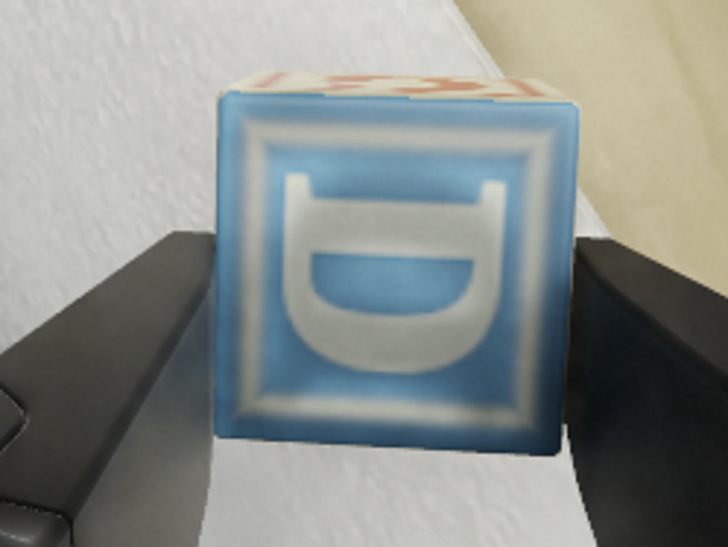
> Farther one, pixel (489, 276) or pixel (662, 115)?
Pixel (662, 115) lies farther out.
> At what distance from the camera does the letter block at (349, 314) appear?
About 105 mm from the camera.
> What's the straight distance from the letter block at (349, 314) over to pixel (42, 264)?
About 157 mm, straight-line.
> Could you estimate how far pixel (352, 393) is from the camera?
106 mm.
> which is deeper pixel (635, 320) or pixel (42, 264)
Pixel (42, 264), it's more distant.
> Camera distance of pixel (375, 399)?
Approximately 106 mm.
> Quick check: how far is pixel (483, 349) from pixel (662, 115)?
Approximately 138 mm.
